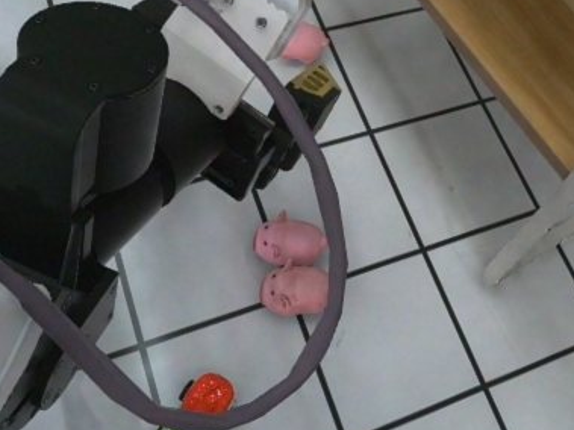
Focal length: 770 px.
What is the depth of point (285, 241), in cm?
51.0
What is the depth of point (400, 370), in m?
0.506
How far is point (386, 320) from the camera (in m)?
0.522
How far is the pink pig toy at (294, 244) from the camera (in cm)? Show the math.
Real span ≈ 4.5 cm
Edge pixels: (259, 227), (319, 257)
Apparent span = √((319 - 259)² + (257 - 227)²) = 67 px
Depth = focal length × real span / apparent span = 770 × 4.5 / 67 = 51.7 cm
